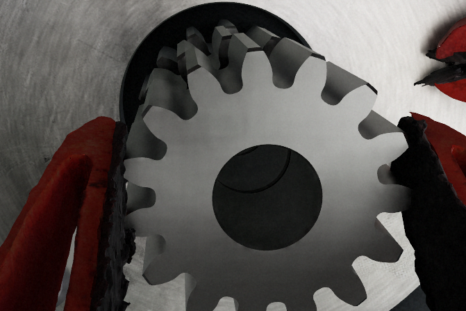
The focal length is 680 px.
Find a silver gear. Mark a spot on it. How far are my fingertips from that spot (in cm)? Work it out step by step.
Where the fingertips would meet: at (256, 149), depth ≈ 10.8 cm
Silver gear: at (326, 166), depth ≈ 9.4 cm
Ahead = object depth - fingertip depth = 9.4 - 10.8 = -1.4 cm
Right of the fingertips ≈ 0.8 cm
Down from the fingertips ≈ 0.1 cm
Total distance = √(ahead² + right² + down²) = √((-1.4)² + 0.8² + 0.1²) = 1.6 cm
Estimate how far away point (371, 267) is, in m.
0.173
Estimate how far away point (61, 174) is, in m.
0.089
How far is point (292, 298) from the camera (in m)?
0.097
